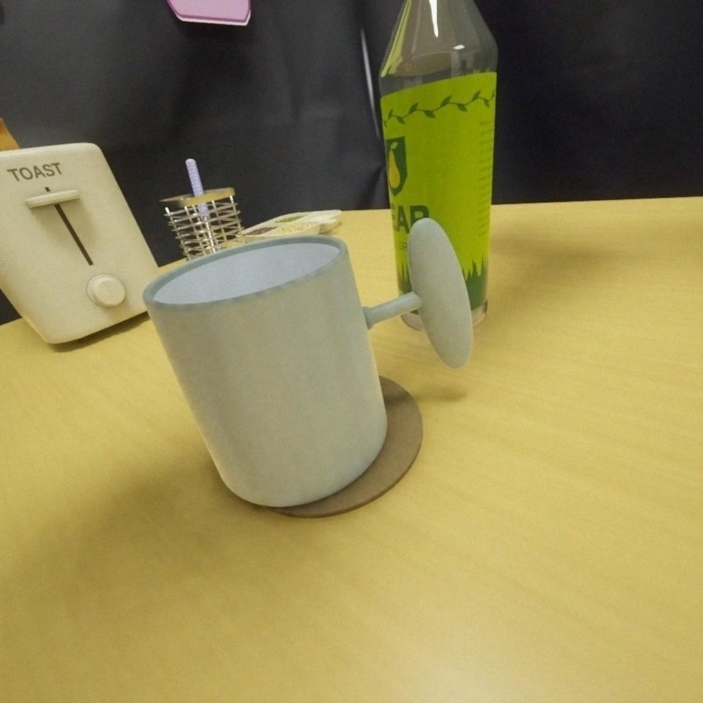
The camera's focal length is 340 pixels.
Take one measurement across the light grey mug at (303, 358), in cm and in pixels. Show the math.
Actual size ≈ 12.4 cm
Opposite edges: (188, 408), (466, 289)
Size in the image = √((466 − 188)² + (408 − 289)²) = 302 px
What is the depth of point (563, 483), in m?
0.14
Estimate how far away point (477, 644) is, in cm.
10.0
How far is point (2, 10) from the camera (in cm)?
47.9
